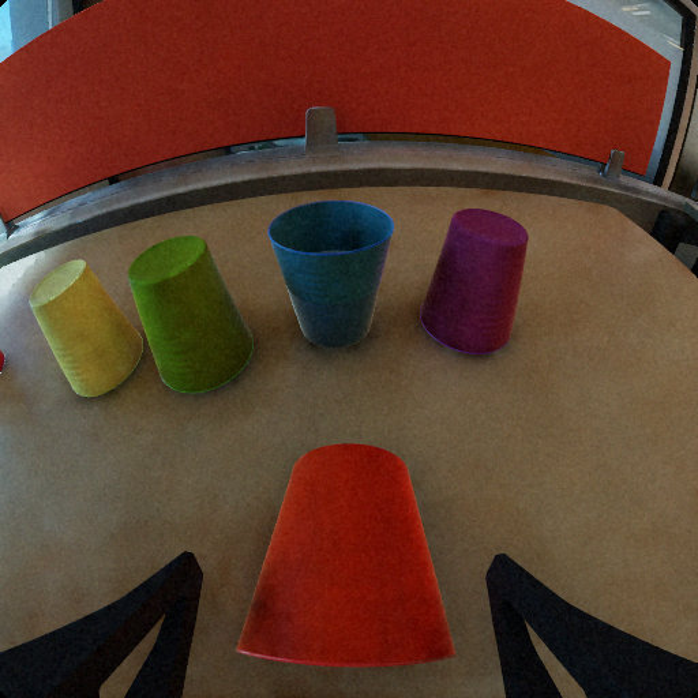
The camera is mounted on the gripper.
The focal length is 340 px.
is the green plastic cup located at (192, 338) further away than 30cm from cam No
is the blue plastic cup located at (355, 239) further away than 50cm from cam No
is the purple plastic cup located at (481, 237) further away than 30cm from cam No
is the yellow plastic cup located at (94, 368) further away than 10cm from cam Yes
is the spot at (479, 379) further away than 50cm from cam No
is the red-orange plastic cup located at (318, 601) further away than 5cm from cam Yes
